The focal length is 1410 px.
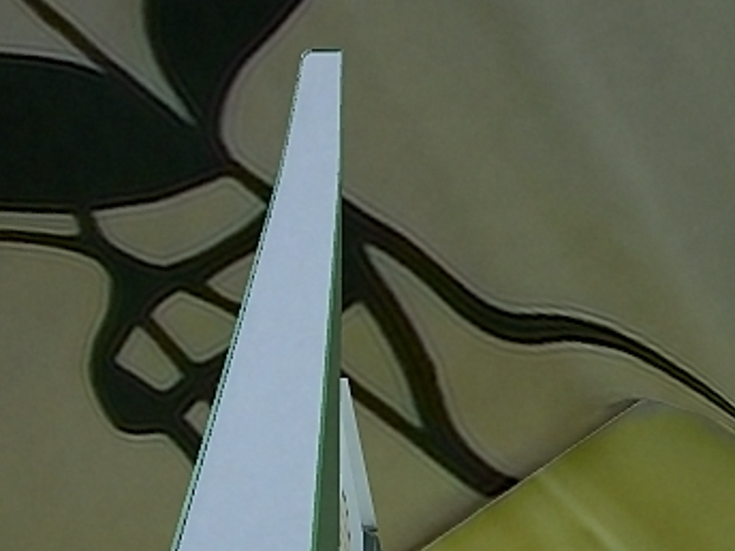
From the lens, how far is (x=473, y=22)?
0.449m

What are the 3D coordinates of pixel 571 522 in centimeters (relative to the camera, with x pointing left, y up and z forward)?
(-7.5, -9.1, 52.2)

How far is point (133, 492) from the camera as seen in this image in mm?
527

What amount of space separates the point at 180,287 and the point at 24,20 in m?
0.107

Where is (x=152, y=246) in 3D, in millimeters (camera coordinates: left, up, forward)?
(76, 10, 494)

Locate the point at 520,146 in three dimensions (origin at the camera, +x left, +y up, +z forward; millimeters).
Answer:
(-50, 42, 475)

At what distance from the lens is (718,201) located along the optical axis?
12.79 inches

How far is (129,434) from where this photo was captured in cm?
51.9

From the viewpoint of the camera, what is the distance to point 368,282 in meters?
0.516

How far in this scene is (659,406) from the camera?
1.828ft

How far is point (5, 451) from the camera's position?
1.680ft

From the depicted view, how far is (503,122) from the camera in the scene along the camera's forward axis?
1.553ft

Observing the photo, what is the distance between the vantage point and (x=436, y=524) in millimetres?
558
